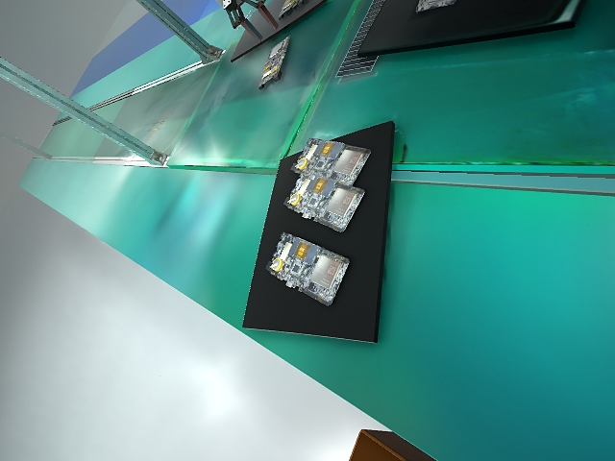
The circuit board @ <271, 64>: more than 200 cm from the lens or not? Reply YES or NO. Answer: NO
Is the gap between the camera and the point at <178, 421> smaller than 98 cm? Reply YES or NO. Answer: NO
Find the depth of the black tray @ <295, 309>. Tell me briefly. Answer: About 54.6 cm.
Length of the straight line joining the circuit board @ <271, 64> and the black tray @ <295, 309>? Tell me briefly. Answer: 66.5 cm
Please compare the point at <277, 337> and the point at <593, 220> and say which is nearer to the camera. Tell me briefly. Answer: Looks like the point at <593, 220>.
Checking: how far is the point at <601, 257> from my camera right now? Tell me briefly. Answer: It's roughly 35.0 cm from the lens.
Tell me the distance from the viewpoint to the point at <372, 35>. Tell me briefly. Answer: 67.4 cm from the camera.
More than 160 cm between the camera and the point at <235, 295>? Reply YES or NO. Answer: NO
